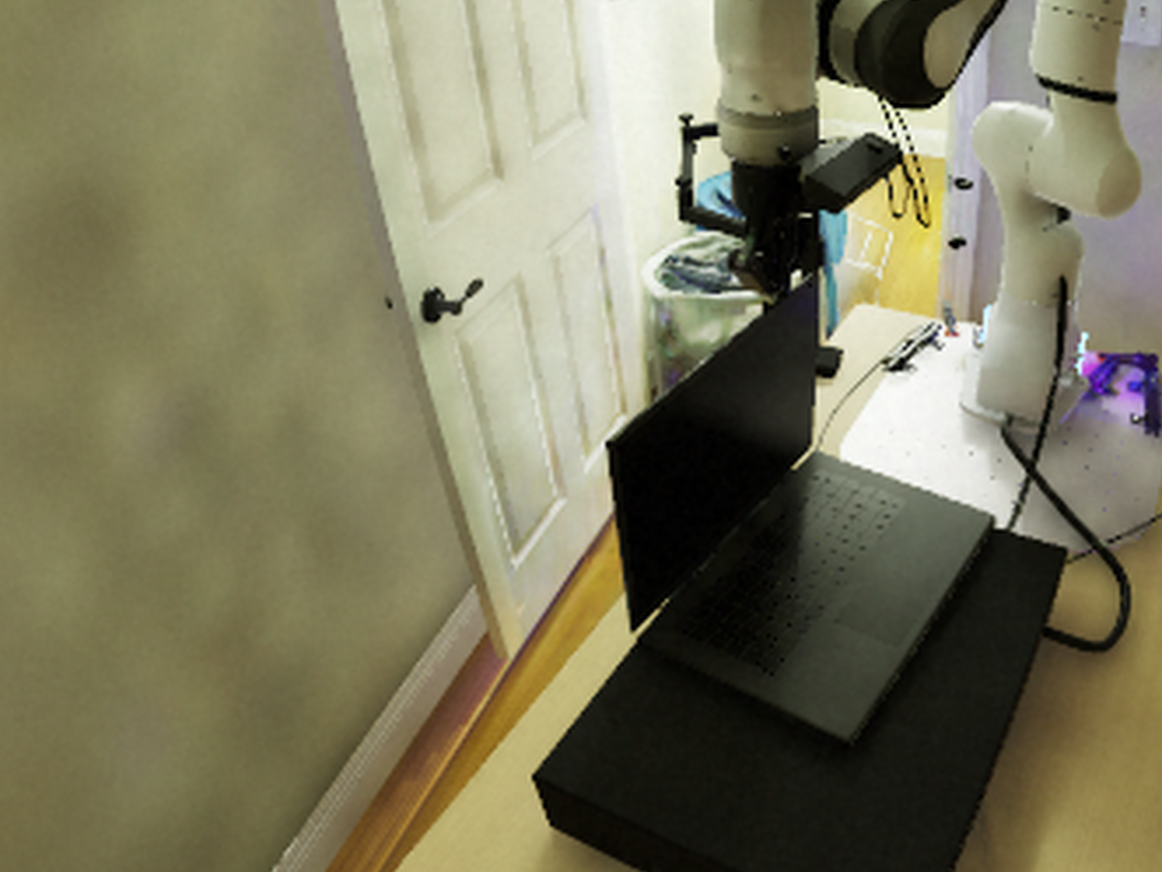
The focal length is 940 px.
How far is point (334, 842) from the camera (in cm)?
175.1
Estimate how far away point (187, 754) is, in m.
1.36
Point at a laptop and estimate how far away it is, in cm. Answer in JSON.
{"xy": [834, 597], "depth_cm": 89.7}
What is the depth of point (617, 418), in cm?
241.0
